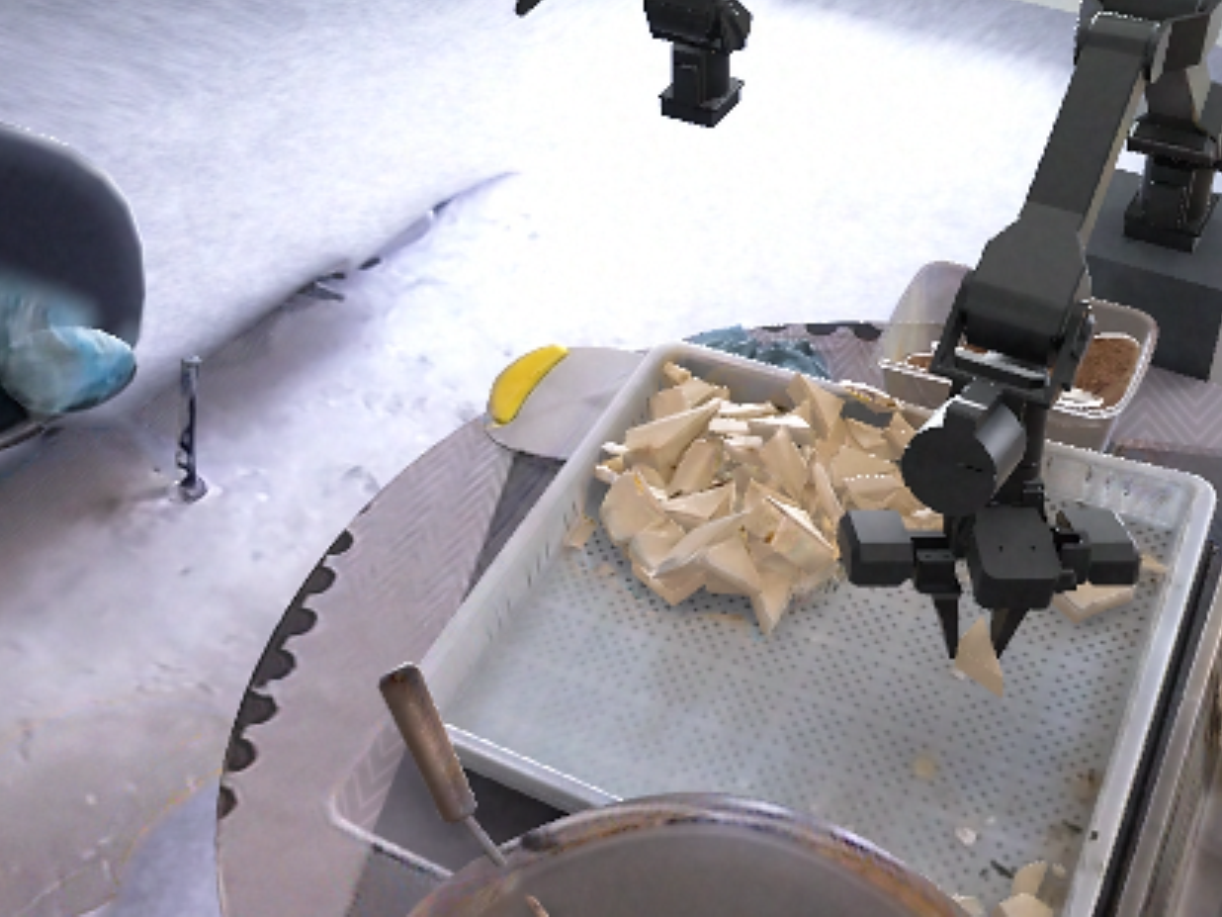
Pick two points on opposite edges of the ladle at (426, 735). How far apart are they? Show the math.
Actual size ~ 11.8 cm
Opposite edges: (394, 668), (481, 848)
Size in pixels = sqrt((481 - 394)**2 + (848 - 668)**2) = 200 px
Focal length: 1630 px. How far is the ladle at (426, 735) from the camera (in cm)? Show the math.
Depth = focal length * actual size / size in pixels = 1630 * 11.8 / 200 = 96.2 cm
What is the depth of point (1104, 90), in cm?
101.6
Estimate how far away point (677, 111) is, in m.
1.615
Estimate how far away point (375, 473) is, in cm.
237.7
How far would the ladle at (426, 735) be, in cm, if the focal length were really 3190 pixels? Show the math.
Depth = focal length * actual size / size in pixels = 3190 * 11.8 / 200 = 188.2 cm
